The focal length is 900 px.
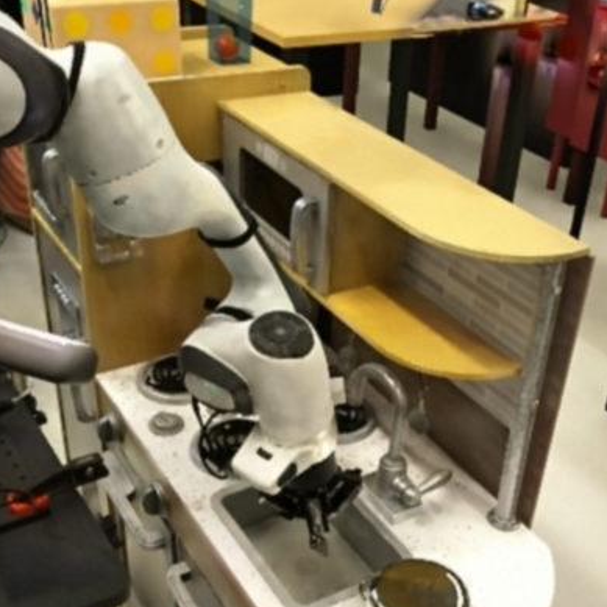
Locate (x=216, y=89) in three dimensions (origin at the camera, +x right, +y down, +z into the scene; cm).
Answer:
(-12.7, -31.4, 137.1)

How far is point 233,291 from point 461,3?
1633mm

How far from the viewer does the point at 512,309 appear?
109.2 centimetres

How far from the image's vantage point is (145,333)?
1.497m

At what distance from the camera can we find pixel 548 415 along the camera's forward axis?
3.638ft

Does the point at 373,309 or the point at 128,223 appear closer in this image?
the point at 128,223

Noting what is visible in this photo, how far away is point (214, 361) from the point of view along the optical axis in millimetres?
988

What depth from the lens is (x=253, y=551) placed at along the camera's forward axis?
1.140 meters

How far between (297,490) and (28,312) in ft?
6.115

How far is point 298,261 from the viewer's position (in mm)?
1212

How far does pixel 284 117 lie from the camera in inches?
52.36

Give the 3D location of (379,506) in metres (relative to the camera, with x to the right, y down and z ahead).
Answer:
(0.104, 0.276, 1.209)

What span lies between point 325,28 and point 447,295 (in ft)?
3.554

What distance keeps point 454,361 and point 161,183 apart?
1.404ft

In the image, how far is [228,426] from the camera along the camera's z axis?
1343 millimetres

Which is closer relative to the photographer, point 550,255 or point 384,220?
point 550,255

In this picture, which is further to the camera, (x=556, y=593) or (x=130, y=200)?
(x=556, y=593)
